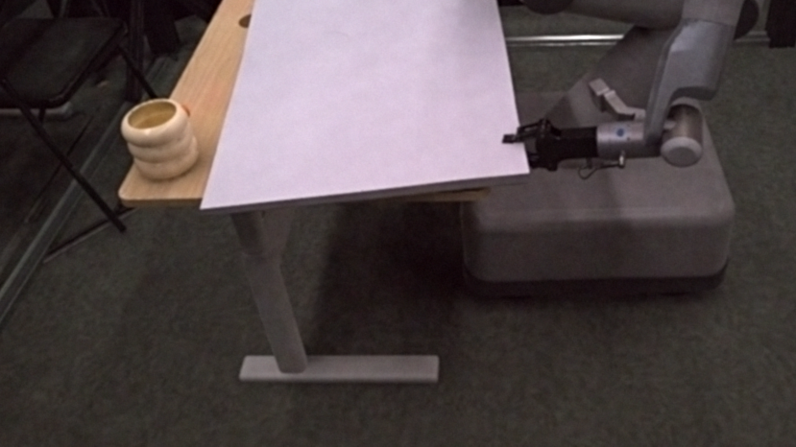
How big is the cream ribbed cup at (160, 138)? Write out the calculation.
True size ≈ 13.3 cm
Endpoints: (150, 100), (170, 177)
Apparent size = √((170 - 150)² + (177 - 100)²) = 80 px
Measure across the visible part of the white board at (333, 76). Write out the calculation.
True size ≈ 49.4 cm
Endpoints: (234, 87), (507, 59)
Apparent size = √((507 - 234)² + (87 - 59)²) = 274 px
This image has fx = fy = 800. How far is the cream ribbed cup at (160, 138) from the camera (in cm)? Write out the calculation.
Depth = focal length · true size / apparent size = 800 · 13.3 / 80 = 133.0 cm
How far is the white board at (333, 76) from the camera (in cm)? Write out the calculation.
Depth = focal length · true size / apparent size = 800 · 49.4 / 274 = 144.2 cm
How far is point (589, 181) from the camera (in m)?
1.717
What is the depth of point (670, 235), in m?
1.644
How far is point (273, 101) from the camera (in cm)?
140.7
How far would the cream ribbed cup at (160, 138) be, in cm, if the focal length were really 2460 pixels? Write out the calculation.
Depth = focal length · true size / apparent size = 2460 · 13.3 / 80 = 409.0 cm
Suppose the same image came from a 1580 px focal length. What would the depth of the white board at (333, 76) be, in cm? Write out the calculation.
Depth = focal length · true size / apparent size = 1580 · 49.4 / 274 = 284.9 cm
